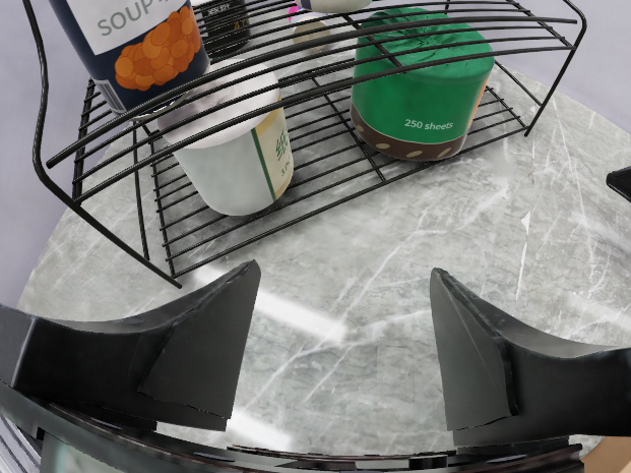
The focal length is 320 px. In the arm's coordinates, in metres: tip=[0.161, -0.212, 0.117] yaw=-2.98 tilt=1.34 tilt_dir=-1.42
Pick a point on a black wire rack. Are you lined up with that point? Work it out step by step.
Black wire rack: pixel (85, 137)
Going straight down, the gripper lands at: (340, 311)
Error right in the image ≈ -0.131 m
Error up in the image ≈ 0.043 m
Image right, in the arm's axes = (cos(yaw), sin(yaw)) = (cos(-2.98), sin(-2.98)) = (-0.987, -0.161)
Image up, in the arm's axes = (-sin(yaw), cos(yaw)) = (0.161, -0.987)
Move = error right · image right + error up · image up = -0.131 · (-0.987, -0.161) + 0.043 · (0.161, -0.987) = (0.136, -0.021) m
New position = tip + move = (0.161, -0.212) + (0.136, -0.021) = (0.297, -0.233) m
Length of the move = √(0.136² + (-0.021)²) = 0.138 m
Lined up (within 0.02 m)? 0.138 ≥ 0.02, so no
